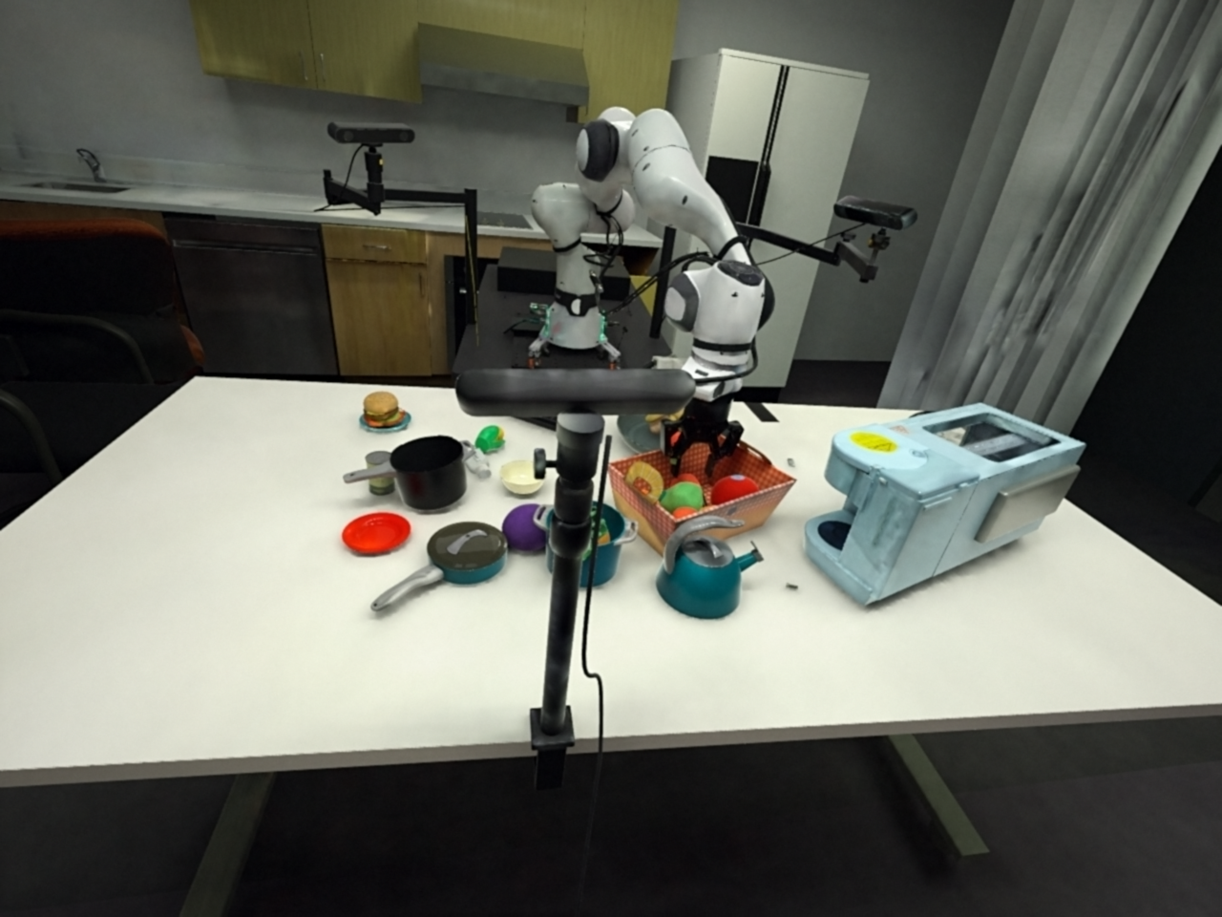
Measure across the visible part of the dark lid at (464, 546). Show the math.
Actual size ≈ 11.1 cm
Opposite edges: (426, 546), (506, 546)
Size in pixels = 506 - 426 = 80 px
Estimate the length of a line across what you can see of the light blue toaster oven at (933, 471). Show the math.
Actual size ≈ 24.6 cm
Opposite edges: (909, 415), (971, 558)
Size in pixels = √((971 - 909)² + (558 - 415)²) = 156 px
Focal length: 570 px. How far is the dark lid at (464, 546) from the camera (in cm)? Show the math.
Depth = focal length × actual size / size in pixels = 570 × 11.1 / 80 = 79.1 cm
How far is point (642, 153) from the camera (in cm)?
95.0
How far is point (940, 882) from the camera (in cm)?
124.1
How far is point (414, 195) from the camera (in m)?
1.468
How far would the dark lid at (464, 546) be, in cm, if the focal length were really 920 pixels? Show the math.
Depth = focal length × actual size / size in pixels = 920 × 11.1 / 80 = 127.7 cm
